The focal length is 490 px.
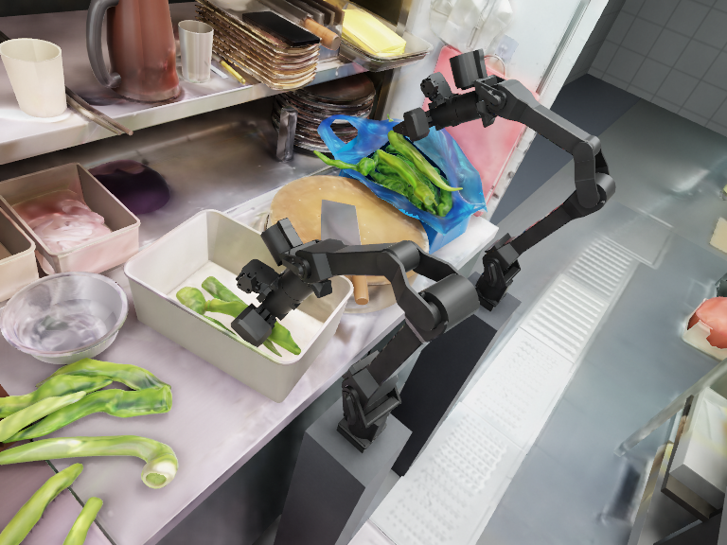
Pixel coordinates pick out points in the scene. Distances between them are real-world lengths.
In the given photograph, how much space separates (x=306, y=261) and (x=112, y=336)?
36.5cm

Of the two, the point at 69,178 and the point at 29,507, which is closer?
the point at 29,507

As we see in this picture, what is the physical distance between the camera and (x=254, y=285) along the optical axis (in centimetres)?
82.9

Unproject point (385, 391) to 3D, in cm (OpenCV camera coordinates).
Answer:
(3.6, 19.1, 77.9)

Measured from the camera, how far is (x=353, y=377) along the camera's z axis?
0.75 metres

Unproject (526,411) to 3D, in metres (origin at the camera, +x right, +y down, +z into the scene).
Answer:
(0.670, 0.569, 1.994)

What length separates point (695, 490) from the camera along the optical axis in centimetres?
136.4

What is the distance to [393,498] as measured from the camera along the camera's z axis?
1615mm

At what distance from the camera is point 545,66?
3.855ft

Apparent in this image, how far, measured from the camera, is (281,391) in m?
0.84

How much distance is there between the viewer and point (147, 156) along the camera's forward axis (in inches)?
49.70

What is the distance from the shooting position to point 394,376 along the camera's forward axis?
2.453 feet

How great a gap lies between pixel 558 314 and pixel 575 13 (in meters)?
1.68

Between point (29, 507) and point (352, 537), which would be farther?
point (352, 537)

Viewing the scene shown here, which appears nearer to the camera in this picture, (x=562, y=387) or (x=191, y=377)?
(x=191, y=377)

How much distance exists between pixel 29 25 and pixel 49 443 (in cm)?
82.4

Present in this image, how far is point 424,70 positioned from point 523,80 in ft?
0.96
